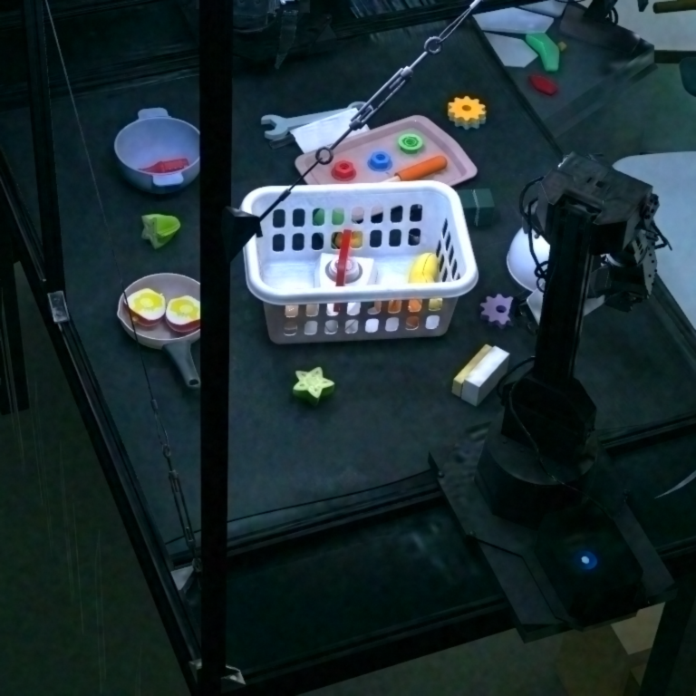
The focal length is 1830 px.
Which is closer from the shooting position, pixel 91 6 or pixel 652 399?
pixel 652 399

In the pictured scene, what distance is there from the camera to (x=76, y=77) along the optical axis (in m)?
2.58

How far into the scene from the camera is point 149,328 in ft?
7.43

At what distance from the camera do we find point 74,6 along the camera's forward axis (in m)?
2.69

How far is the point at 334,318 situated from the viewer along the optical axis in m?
2.22

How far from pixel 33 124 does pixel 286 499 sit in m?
0.51

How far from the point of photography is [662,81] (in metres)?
3.37

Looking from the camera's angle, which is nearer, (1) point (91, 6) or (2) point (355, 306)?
(2) point (355, 306)

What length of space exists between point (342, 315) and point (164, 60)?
602 mm

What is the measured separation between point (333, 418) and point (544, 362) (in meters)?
0.34

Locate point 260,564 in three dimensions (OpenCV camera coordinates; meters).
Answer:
(-0.097, 0.239, 2.025)

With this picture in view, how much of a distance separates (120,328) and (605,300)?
600mm

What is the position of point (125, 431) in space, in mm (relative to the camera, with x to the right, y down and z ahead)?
(-261, 99, 2147)

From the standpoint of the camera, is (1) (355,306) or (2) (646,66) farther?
(2) (646,66)

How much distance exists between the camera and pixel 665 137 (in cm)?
325.8

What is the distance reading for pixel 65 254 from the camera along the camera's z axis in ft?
7.72

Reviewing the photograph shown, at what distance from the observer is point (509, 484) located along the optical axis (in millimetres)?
2004
